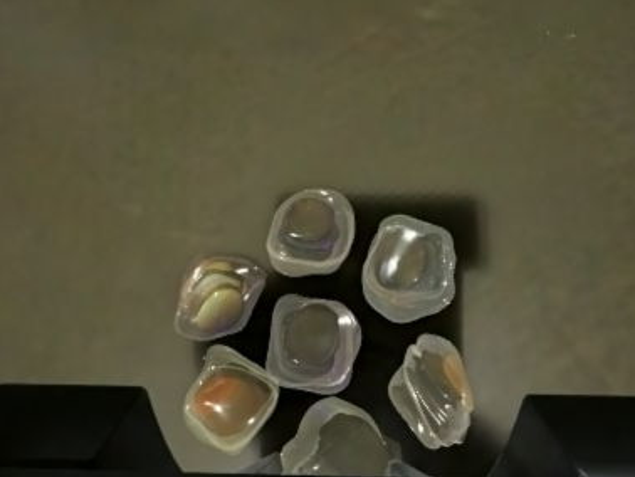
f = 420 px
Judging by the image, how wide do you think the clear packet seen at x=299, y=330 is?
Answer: 4.2 centimetres
